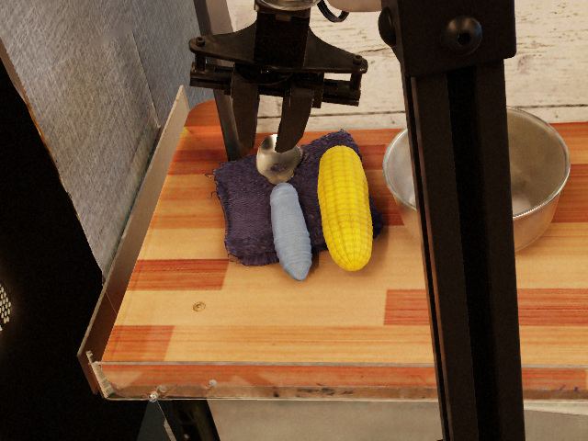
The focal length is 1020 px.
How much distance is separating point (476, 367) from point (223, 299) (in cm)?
38.8

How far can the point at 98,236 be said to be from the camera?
0.710 meters

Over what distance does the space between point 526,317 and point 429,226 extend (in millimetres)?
376

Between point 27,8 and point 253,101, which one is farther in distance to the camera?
point 27,8

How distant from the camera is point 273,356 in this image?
0.606 m

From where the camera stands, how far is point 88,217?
69.6 centimetres

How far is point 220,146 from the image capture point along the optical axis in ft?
2.521

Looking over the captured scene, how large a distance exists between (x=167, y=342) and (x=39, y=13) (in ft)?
0.736

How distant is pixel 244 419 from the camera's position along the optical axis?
639mm

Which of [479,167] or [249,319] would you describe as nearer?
[479,167]

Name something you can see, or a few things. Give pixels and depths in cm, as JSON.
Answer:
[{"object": "yellow corn cob", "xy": [337, 178], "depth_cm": 65.3}, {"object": "spoon", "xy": [291, 228], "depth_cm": 66.0}, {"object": "purple towel", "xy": [251, 226], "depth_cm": 68.6}]

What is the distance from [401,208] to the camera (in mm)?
636

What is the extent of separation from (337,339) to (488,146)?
0.388 m

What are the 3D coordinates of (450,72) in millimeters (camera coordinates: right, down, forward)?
(35, -33, 227)

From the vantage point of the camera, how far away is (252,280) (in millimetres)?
656

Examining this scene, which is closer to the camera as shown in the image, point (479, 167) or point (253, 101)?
point (479, 167)

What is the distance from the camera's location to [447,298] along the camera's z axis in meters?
0.251

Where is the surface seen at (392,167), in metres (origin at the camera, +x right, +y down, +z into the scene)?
(0.064, -0.034, 0.662)
